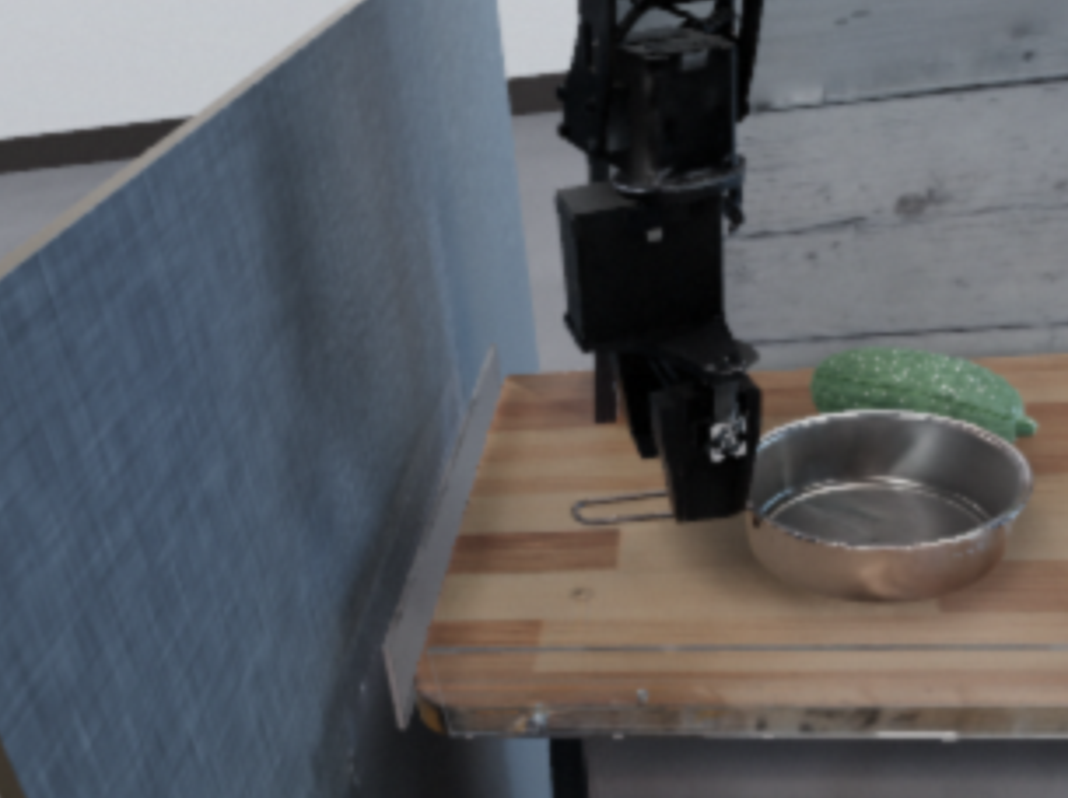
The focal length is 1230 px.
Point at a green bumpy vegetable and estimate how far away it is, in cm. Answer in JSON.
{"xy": [940, 372], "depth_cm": 46.5}
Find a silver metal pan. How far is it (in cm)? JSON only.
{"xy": [838, 498], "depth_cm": 47.2}
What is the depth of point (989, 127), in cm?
50.3
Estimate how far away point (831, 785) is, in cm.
41.9
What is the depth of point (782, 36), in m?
0.499
